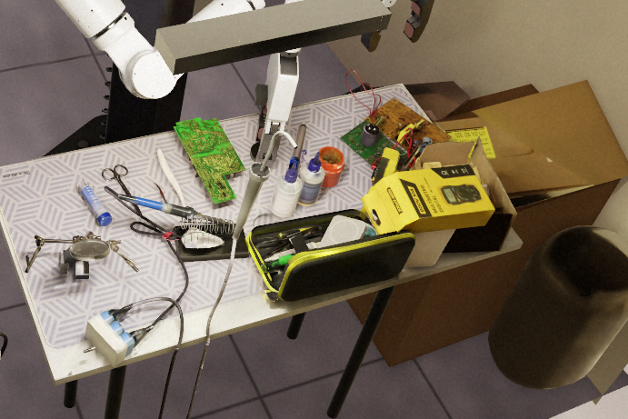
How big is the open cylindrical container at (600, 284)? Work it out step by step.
Actual span ≈ 49.6 cm
Edge pixels: (510, 380), (617, 234)
Span in pixels = √((617 - 510)² + (380 - 234)²) = 181 px
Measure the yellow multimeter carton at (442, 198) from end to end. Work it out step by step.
Actual span ≈ 23.2 cm
Edge pixels: (364, 207), (487, 193)
Span in pixels = √((487 - 364)² + (207 - 193)²) = 124 px
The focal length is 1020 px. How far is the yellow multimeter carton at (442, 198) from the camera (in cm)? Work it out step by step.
Distance from the camera = focal length · actual span / span in pixels = 1020 · 23.2 / 124 = 190.8 cm
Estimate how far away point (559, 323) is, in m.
2.55
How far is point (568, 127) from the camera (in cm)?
254.3
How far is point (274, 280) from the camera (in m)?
1.95
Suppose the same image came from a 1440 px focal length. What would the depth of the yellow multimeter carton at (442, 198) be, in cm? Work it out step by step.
Distance from the camera = focal length · actual span / span in pixels = 1440 · 23.2 / 124 = 269.4 cm
